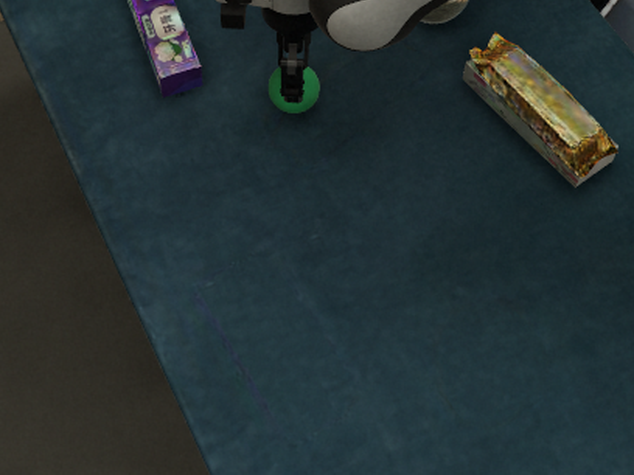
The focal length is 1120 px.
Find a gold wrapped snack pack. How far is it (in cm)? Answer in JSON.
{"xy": [505, 72], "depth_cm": 135.3}
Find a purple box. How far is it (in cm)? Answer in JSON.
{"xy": [160, 31], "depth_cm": 144.2}
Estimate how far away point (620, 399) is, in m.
1.20
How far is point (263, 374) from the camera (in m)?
1.23
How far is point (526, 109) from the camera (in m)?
1.33
